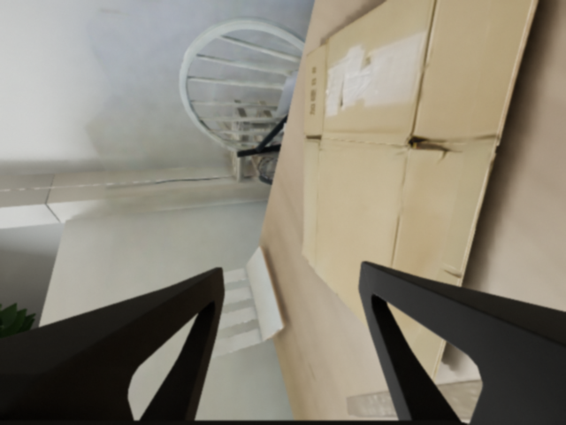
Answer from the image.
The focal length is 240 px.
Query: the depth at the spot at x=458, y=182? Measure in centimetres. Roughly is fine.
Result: 16 centimetres
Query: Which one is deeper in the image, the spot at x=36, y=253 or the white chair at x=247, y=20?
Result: the spot at x=36, y=253
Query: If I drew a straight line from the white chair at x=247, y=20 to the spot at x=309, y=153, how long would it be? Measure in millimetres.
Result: 442 millimetres
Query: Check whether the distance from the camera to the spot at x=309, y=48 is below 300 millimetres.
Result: no
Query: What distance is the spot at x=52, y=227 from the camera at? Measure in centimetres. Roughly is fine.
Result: 122 centimetres
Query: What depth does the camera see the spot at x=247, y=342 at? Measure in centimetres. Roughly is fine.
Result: 66 centimetres
